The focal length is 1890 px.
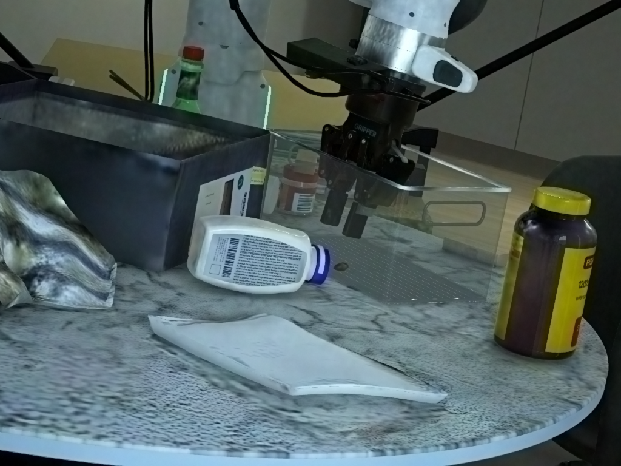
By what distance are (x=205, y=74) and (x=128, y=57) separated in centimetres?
95.2

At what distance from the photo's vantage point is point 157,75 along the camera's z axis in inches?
130.40

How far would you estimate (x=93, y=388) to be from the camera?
152.5 centimetres

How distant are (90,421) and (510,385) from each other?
447mm

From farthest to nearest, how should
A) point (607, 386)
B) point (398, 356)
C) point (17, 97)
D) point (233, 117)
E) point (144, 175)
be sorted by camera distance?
point (233, 117), point (607, 386), point (17, 97), point (144, 175), point (398, 356)

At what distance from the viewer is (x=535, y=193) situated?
181.6 centimetres

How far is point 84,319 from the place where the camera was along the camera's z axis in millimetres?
1708

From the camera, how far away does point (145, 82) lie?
267.8 cm

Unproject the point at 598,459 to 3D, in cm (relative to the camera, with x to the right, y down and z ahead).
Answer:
(36.0, 28.3, 236.7)

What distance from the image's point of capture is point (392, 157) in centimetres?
195.3

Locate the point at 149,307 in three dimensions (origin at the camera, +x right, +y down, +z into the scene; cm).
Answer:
(-15.2, 7.0, 178.1)

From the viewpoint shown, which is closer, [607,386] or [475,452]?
[475,452]

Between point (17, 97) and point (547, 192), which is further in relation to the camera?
point (17, 97)

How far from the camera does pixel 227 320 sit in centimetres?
175.5

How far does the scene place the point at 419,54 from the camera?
1949mm

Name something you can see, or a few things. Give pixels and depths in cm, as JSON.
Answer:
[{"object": "yellow capped brown jar", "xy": [523, 319], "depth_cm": 181.5}, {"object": "green bottle", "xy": [191, 72], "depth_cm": 221.1}, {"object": "flat white rectangle", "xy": [265, 361], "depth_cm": 162.4}, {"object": "white bottle", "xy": [211, 255], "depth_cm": 185.4}]

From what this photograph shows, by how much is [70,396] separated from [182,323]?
0.781ft

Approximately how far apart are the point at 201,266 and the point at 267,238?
7.1 cm
